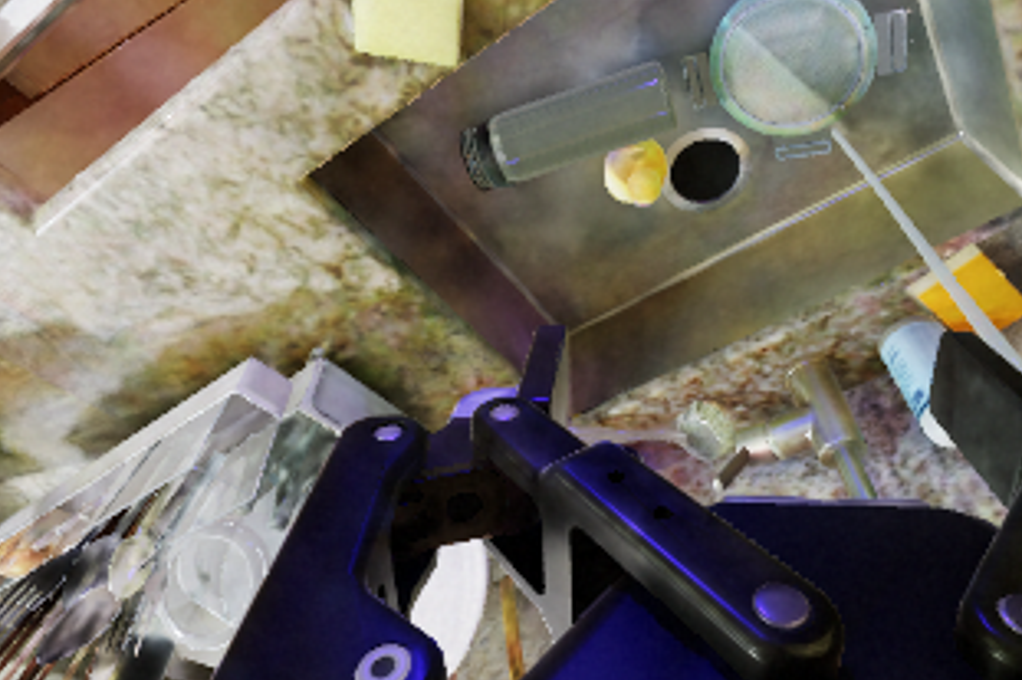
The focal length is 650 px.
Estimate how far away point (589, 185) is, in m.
0.720
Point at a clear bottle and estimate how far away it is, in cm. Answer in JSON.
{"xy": [632, 103], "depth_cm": 59.5}
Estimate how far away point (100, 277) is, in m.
0.560
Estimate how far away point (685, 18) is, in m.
0.613
